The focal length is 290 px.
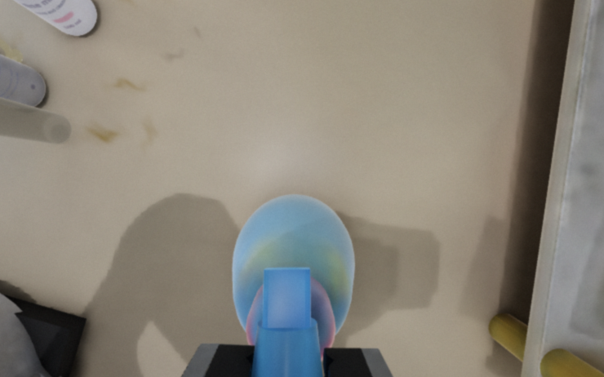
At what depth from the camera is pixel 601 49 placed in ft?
0.678

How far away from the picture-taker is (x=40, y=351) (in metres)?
0.237

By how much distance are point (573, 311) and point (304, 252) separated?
22.6cm

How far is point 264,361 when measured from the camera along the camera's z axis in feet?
0.205

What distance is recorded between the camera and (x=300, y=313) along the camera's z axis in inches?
2.65

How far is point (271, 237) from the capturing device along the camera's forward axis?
0.136 m

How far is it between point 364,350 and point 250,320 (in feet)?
0.139

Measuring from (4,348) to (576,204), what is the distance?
1.450ft

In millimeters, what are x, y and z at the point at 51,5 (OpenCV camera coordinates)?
(-183, -134, 211)

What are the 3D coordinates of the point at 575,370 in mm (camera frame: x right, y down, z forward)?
(181, 121, 191)

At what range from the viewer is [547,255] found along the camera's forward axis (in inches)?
8.53

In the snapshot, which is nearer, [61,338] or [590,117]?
[590,117]

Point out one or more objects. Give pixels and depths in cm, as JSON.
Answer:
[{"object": "slim translucent bottle", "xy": [50, 125], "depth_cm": 22.9}]

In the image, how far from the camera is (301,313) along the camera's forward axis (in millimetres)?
67

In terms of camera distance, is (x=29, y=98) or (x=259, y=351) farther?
(x=29, y=98)

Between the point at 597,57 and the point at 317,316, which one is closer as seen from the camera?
the point at 317,316

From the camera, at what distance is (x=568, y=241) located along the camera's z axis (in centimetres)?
21.0

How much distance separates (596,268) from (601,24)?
0.175m
